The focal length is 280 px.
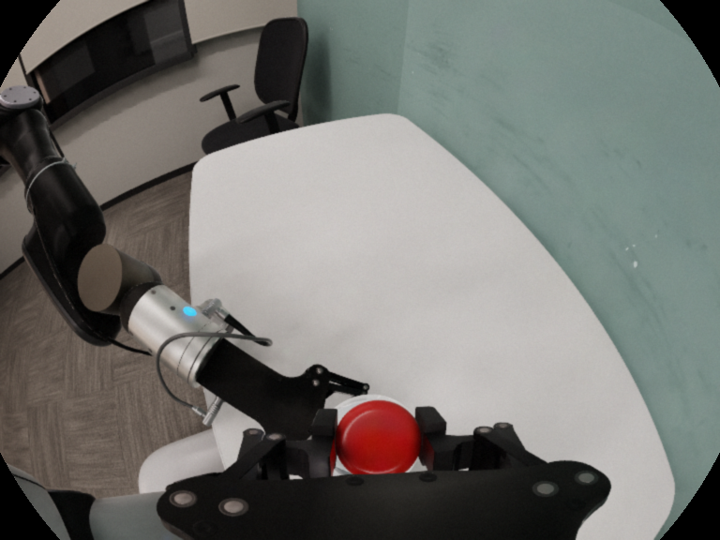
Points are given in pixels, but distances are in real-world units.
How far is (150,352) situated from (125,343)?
1374 millimetres

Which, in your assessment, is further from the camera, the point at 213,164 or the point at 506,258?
the point at 213,164

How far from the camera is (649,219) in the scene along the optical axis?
22.9 centimetres

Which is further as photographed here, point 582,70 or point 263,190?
point 263,190

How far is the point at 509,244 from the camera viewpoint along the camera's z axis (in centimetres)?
44.3

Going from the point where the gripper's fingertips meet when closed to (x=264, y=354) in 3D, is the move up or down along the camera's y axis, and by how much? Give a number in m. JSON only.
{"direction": "down", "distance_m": 0.043}

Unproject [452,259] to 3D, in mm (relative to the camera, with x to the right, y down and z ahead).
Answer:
(145, -17, 420)

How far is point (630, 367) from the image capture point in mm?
292

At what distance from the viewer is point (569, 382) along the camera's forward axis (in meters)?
0.298

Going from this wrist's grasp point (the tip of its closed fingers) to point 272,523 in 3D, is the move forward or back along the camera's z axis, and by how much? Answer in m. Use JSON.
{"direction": "back", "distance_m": 0.065}

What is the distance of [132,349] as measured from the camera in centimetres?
20.4

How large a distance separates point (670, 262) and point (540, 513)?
17.15 inches

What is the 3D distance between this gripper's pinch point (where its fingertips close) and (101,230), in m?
0.300

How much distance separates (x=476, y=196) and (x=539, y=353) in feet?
1.078

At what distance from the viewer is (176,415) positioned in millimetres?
874

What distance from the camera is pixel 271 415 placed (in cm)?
18.6

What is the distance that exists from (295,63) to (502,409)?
1421 millimetres

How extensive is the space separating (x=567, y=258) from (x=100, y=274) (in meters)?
0.630

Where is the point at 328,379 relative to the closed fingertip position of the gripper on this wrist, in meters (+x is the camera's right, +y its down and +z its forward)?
(-0.032, 0.025, 0.117)

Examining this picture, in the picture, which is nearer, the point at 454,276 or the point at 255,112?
the point at 454,276

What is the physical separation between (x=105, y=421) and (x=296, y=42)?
6.575ft

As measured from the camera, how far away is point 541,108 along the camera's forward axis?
1.110ft

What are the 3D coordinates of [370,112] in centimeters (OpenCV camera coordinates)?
(4.0, -57.8, 91.2)

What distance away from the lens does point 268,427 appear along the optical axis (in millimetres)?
181

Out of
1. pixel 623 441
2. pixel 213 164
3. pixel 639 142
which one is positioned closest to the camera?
pixel 639 142

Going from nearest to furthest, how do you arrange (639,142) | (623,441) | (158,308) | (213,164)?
(158,308), (639,142), (623,441), (213,164)

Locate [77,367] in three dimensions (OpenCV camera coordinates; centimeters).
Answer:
(-157.2, 54.5, 89.9)
